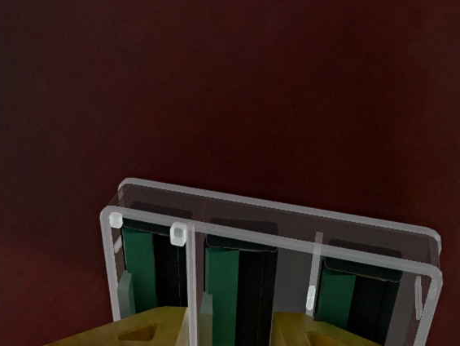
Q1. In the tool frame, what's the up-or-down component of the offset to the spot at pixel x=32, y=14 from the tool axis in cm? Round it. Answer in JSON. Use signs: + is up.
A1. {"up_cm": 5}

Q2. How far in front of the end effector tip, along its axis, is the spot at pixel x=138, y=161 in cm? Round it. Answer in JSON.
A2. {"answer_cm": 1}

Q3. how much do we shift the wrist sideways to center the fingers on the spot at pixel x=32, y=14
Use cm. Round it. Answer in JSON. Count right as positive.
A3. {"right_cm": -3}

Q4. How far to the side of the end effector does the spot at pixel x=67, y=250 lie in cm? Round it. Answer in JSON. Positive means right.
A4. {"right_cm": -3}

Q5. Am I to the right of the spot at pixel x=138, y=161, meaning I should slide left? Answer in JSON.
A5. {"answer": true}

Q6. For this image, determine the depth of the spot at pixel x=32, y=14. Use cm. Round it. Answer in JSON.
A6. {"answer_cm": 8}

